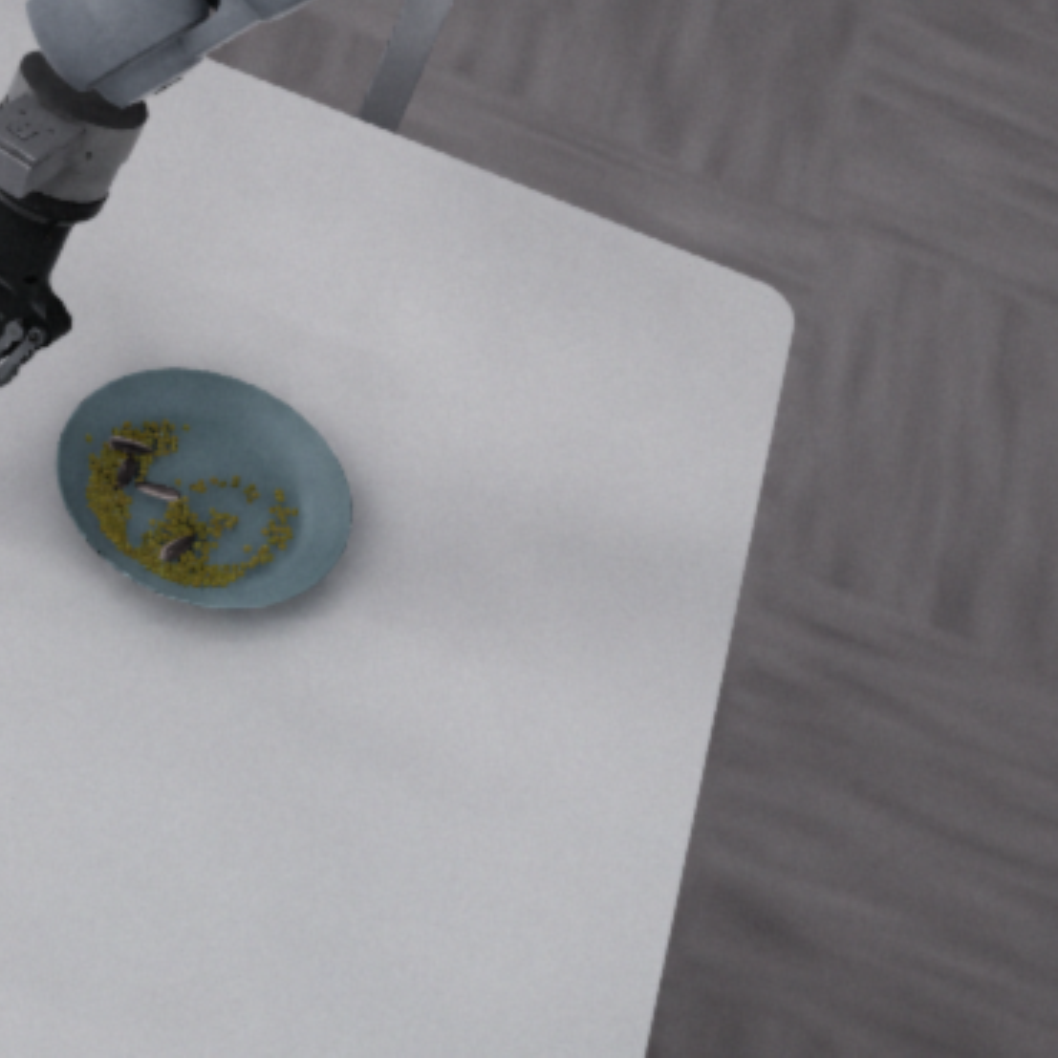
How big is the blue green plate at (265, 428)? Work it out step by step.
True size ~ 18.3 cm
Edges: (69, 420), (341, 556)
Size in the image = sqrt((341 - 69)**2 + (556 - 420)**2) = 304 px
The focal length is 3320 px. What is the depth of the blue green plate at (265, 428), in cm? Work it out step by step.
Depth = focal length * true size / size in the image = 3320 * 18.3 / 304 = 199.9 cm
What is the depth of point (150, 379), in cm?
204.6
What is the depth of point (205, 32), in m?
1.773
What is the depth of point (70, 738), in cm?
188.5
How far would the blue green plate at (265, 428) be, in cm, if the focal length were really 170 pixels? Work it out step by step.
Depth = focal length * true size / size in the image = 170 * 18.3 / 304 = 10.2 cm
